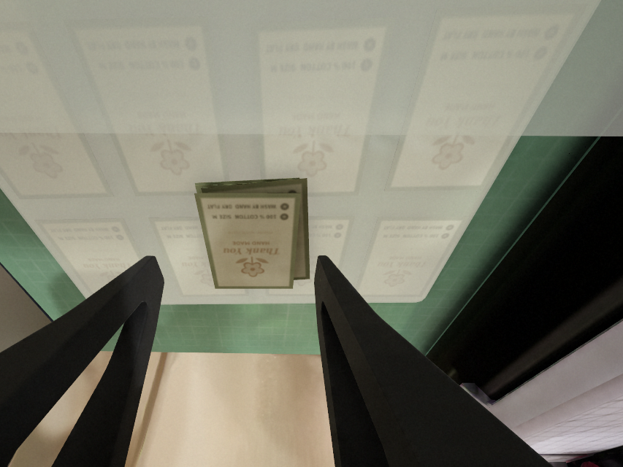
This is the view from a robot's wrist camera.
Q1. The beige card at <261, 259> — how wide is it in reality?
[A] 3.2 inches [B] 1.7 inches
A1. [B] 1.7 inches

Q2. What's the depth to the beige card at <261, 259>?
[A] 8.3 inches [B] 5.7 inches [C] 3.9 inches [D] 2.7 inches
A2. [B] 5.7 inches

